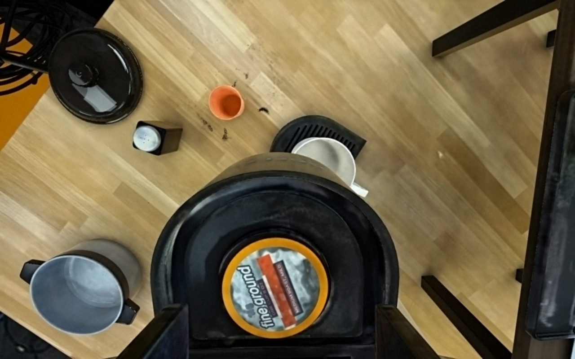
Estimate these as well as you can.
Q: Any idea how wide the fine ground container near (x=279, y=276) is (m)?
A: ~0.050 metres.
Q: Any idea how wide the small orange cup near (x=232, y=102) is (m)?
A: ~0.041 metres.
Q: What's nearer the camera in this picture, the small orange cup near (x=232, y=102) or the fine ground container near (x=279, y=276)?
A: The fine ground container.
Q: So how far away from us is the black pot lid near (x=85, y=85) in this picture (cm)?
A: ~33.0 centimetres.
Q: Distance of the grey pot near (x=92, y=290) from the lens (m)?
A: ~0.423 metres.
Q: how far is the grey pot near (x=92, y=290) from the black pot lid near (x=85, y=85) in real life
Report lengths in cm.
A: ~31.7 centimetres.
